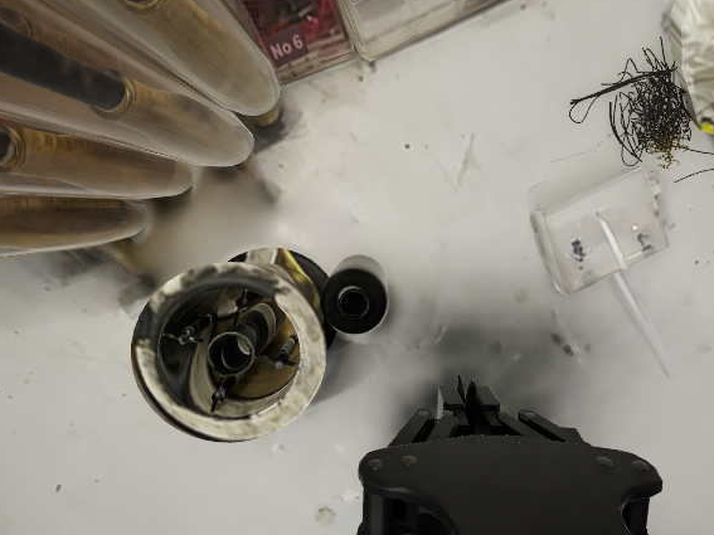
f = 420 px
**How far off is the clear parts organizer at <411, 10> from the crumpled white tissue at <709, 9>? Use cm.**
around 14.8cm

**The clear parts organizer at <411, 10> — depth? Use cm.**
around 19.0cm

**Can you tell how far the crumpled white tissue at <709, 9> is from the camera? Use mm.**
around 187mm

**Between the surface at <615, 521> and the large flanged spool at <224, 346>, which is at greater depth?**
the large flanged spool at <224, 346>

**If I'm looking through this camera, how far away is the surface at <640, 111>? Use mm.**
around 206mm

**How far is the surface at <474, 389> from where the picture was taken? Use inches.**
around 7.0in

